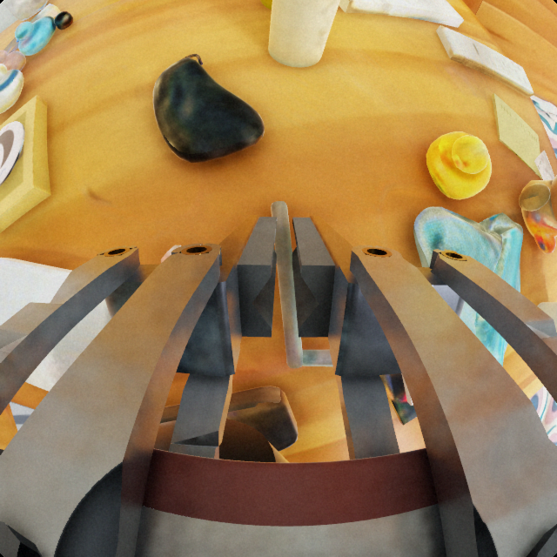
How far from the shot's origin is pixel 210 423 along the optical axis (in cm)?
4.3

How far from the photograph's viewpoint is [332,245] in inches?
2.78

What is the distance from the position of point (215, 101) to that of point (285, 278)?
0.105 m

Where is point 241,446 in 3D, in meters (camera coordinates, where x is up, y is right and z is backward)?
(-0.057, -0.013, -0.079)

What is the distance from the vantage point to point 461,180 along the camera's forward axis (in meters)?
0.130

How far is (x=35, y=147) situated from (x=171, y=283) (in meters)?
0.197

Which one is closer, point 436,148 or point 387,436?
point 387,436

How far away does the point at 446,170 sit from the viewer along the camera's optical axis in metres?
0.133

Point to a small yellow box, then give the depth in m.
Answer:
(32,166), 0.114 m

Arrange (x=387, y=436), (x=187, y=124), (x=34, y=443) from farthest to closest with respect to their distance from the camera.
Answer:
(x=187, y=124) > (x=387, y=436) > (x=34, y=443)

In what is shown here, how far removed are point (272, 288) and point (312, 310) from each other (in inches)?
0.92

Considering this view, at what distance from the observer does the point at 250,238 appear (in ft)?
0.262

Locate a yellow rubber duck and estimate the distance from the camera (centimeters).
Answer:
(462, 155), 11.6 centimeters

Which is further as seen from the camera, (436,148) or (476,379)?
(436,148)

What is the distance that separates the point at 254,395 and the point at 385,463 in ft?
0.414

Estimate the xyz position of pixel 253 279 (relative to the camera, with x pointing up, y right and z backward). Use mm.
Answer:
(0, -6, -60)

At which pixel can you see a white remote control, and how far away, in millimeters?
(478, 59), 151 millimeters

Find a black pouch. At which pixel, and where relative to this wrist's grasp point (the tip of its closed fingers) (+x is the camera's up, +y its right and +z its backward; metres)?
[179,111], offset (0.075, -0.057, -0.006)

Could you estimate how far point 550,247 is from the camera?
5.77 inches

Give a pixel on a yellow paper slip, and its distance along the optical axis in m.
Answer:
[516, 139], 0.161 m

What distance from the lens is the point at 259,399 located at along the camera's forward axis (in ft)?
0.411

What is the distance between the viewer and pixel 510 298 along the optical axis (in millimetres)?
30
